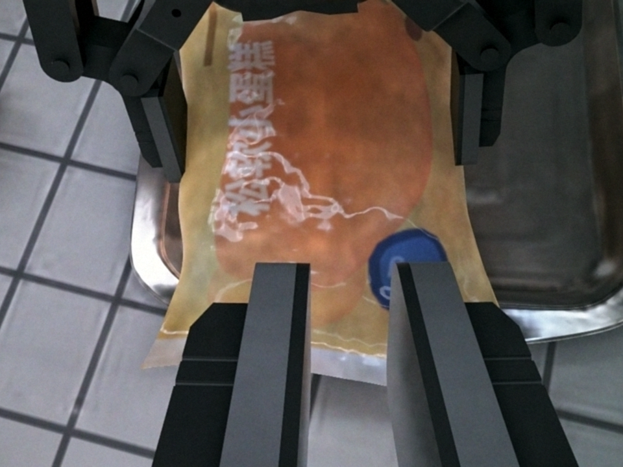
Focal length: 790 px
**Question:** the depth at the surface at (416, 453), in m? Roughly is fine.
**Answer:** 0.08 metres

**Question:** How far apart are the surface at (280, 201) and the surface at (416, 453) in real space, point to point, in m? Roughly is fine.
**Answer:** 0.16 metres

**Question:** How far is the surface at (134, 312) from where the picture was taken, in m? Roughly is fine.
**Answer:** 0.28 metres

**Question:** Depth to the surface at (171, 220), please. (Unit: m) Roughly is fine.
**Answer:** 0.28 metres

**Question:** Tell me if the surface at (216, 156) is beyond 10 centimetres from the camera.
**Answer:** yes

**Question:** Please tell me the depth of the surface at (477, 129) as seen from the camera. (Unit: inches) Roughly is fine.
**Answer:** 9 inches

